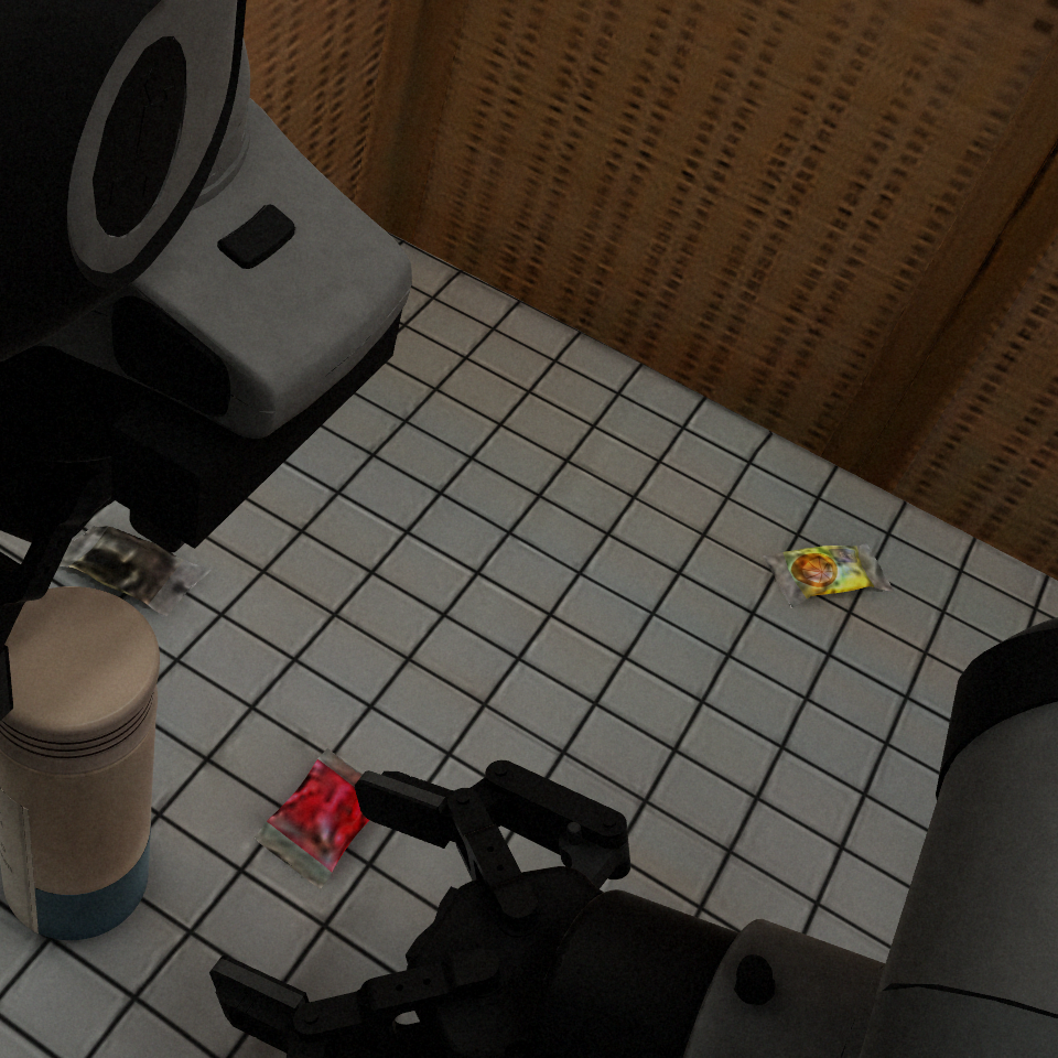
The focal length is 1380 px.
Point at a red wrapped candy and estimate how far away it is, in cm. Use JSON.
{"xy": [320, 827], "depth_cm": 65.1}
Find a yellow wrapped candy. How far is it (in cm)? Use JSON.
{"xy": [827, 571], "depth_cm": 81.2}
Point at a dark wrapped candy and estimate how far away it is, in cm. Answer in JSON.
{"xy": [126, 572], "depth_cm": 73.0}
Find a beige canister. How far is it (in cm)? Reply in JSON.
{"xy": [49, 835], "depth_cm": 53.2}
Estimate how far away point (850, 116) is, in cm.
103.1
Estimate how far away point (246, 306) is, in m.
0.305
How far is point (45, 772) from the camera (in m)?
0.496
